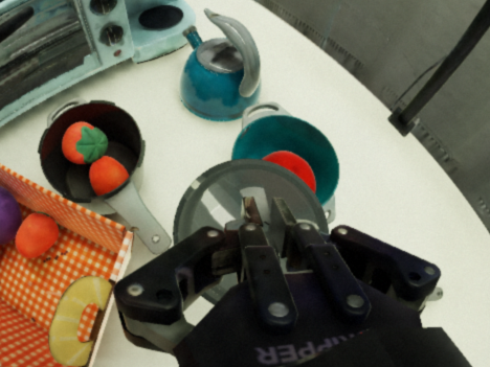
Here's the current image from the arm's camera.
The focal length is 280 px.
[request] How far forward is the light blue toaster oven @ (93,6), measured from the fingertips along where the gripper points in centimeters? Reply in plain English.
[reply] About 17.6 cm, forward only.
[request] How far forward is the blue toy kettle @ (230,105), measured from the fingertips along where the gripper points in centimeters? Reply in plain English.
[reply] About 20.9 cm, forward only.
[request] What lateral offset do the fingertips have to make up to be aligned with the light blue toaster oven in centimeters? Reply in plain English.
[reply] About 18.2 cm left.
[request] to point at the blue toy kettle @ (230,105) how must the gripper move in left right and up down
Measure in centimeters. Reply in plain English.
[reply] Move 0.7 cm left and 5.0 cm up to align with the blue toy kettle @ (230,105).
[request] Is the light blue toaster oven higher or lower than the gripper's aim point in the wrist camera, and by what distance in centimeters? Reply in plain English.
[reply] Nudge it 18.7 cm up.
